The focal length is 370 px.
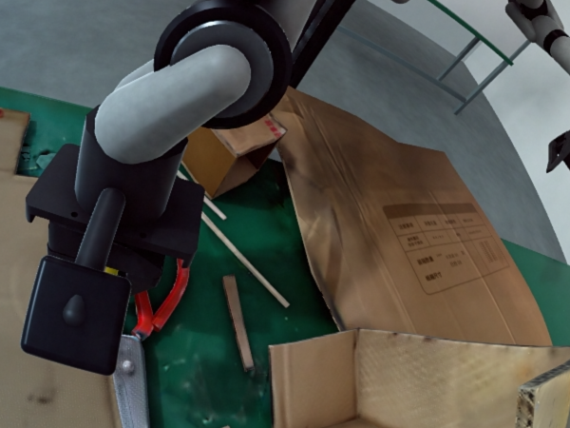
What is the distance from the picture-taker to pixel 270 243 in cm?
37.4

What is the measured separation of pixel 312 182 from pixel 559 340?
601 millimetres

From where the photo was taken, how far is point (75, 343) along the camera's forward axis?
0.121 m

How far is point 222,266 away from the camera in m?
0.334

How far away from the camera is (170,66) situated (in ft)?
0.432

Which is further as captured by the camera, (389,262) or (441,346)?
(389,262)

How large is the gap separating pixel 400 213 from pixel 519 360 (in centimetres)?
27.2

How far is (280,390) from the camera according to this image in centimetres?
26.9

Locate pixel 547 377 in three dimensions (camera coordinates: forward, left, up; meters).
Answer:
(0.097, -0.093, -0.058)

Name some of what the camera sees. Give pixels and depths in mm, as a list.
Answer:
- scissors (134, 411): 218 mm
- long wooden stick (252, 268): 342 mm
- short flat strip (233, 293): 319 mm

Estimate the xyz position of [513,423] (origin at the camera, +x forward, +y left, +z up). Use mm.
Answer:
(158, -131, -122)

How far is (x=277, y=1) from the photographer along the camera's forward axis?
131 mm

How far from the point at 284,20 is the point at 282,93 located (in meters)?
0.032

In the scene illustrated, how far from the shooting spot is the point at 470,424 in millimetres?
185

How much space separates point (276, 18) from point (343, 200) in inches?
10.65

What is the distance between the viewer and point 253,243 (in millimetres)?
364

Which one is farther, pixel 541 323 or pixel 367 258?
pixel 541 323
